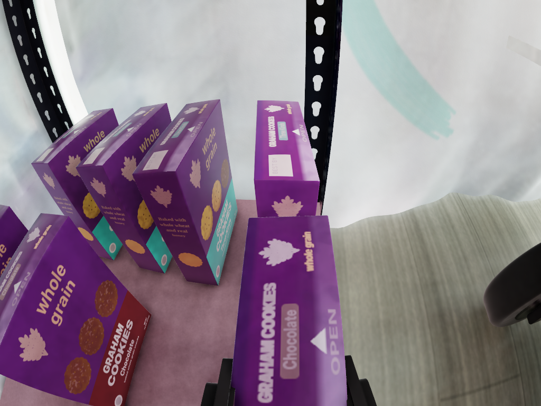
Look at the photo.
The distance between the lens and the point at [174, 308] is 31.0 centimeters.
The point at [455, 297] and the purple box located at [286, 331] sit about 44.1 centimeters from each other.
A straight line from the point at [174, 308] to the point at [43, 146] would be 36.1 centimeters long.
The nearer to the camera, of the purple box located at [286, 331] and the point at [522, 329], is the purple box located at [286, 331].
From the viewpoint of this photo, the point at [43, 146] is 33.8 centimeters away.
